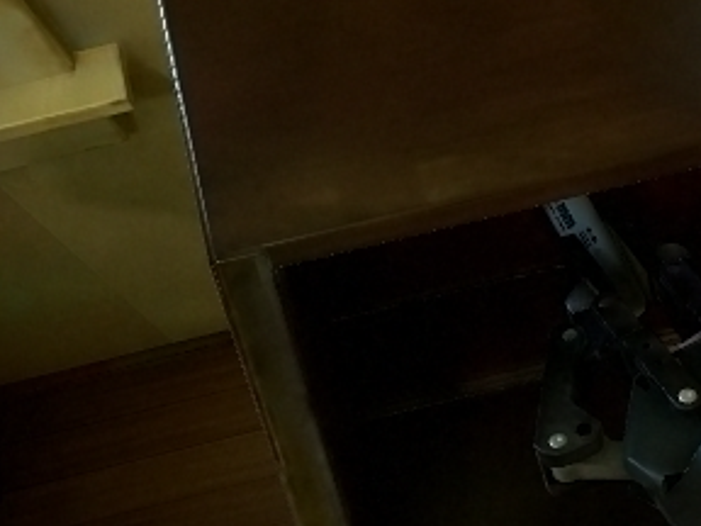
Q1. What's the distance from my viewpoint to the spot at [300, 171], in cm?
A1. 42.0

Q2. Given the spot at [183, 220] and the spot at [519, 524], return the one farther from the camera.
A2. spot at [183, 220]

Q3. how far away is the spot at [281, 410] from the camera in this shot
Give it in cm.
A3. 44.2

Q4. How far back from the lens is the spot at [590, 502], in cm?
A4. 62.3

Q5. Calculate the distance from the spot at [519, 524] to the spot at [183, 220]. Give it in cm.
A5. 61.0

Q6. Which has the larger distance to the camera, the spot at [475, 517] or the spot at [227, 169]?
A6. spot at [475, 517]

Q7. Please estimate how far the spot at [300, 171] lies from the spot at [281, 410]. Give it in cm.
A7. 8.5

